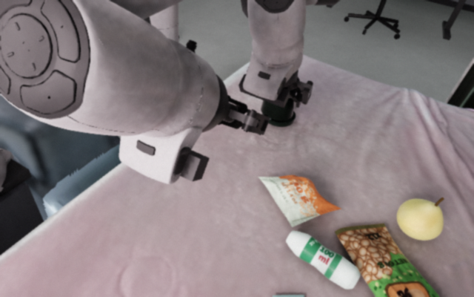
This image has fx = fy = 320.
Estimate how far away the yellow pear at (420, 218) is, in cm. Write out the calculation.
Actual size ≈ 6.8 cm
Edges: (420, 198), (420, 239)
Apparent size = 239 - 198 = 41 px
Distance from the camera = focal length * actual size / apparent size = 320 * 6.8 / 41 = 53.1 cm
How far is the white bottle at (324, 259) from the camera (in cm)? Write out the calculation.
Actual size ≈ 3.4 cm
Edges: (318, 269), (331, 250)
Apparent size = sqrt((331 - 318)^2 + (269 - 250)^2) = 23 px
Distance from the camera = focal length * actual size / apparent size = 320 * 3.4 / 23 = 47.3 cm
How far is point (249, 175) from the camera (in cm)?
63.7
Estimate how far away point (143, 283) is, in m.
0.45
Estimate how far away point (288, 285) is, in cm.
47.7
